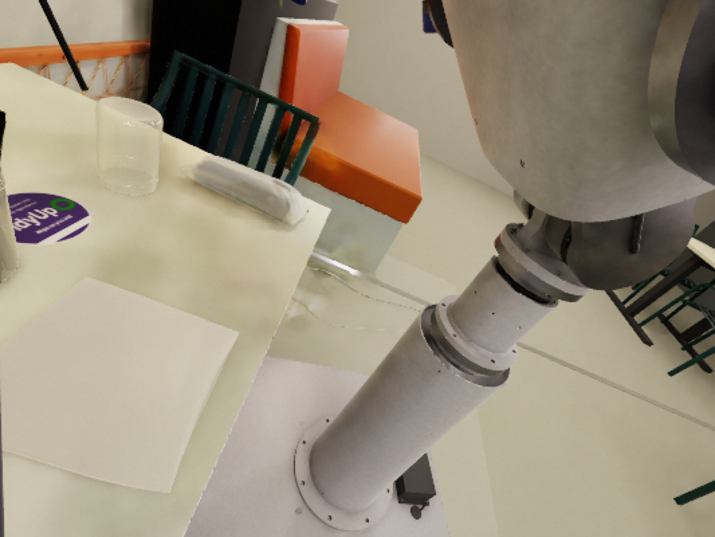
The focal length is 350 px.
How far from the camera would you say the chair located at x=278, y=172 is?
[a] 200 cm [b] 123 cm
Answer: [b]
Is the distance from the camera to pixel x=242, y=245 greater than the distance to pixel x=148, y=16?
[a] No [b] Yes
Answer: [a]
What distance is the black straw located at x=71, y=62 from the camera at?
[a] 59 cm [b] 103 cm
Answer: [a]
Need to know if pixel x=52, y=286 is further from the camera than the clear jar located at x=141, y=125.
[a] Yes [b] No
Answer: [b]
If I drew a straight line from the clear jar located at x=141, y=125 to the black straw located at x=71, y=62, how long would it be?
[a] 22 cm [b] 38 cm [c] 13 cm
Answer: [a]
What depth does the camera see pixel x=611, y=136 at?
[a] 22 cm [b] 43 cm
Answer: [a]
